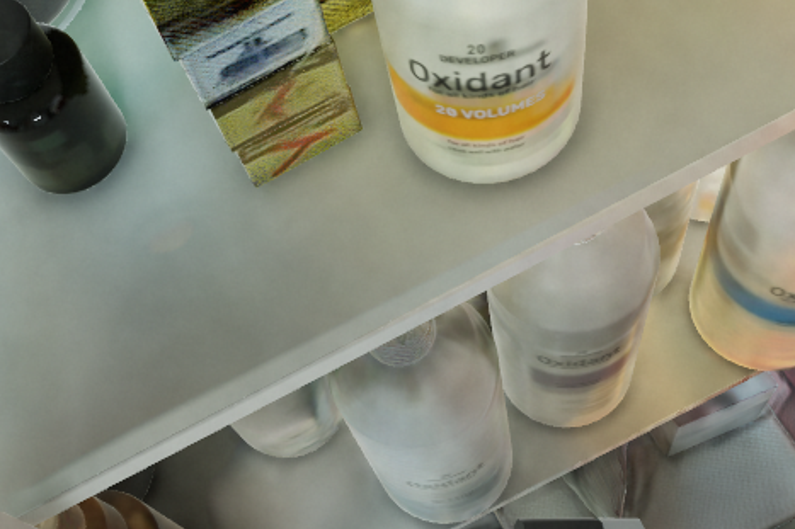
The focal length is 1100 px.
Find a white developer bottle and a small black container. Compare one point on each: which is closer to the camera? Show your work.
White developer bottle: pixel (462, 456), depth ≈ 57.2 cm
Small black container: pixel (85, 148), depth ≈ 40.9 cm
Comparison: 40.9 < 57.2
Closer to the camera: small black container
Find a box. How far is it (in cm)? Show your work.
Pixel: (227, 56)
Opposite edges: (192, 86), (319, 1)
Apparent span = sqrt((319 - 192)^2 + (86 - 1)^2) = 153 px
True span ≈ 4.8 cm
Distance = focal length * true span / apparent span = 1100 * 4.8 / 153 = 34.5 cm
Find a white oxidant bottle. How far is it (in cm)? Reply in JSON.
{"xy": [463, 14], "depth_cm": 30.4}
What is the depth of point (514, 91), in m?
0.337
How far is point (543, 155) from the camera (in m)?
0.381
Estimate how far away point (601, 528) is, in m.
0.131
